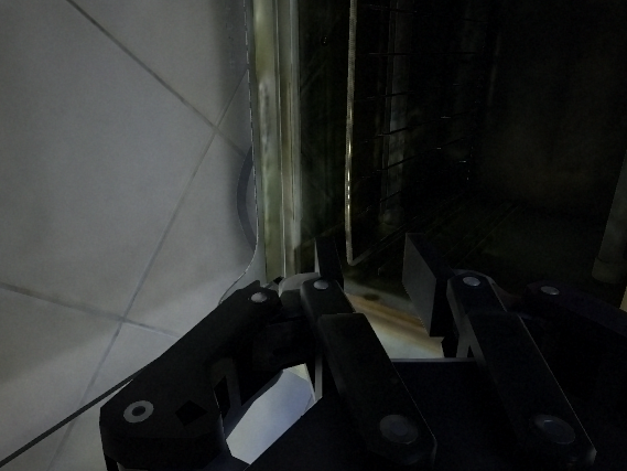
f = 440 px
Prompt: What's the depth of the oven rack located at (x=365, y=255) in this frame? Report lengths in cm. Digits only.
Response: 25.4

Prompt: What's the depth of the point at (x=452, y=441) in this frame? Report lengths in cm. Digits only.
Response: 8.1

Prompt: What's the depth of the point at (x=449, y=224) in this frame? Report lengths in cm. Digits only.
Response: 33.4

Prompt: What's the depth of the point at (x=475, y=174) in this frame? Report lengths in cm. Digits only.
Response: 38.3

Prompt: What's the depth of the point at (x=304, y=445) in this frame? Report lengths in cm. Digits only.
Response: 8.1

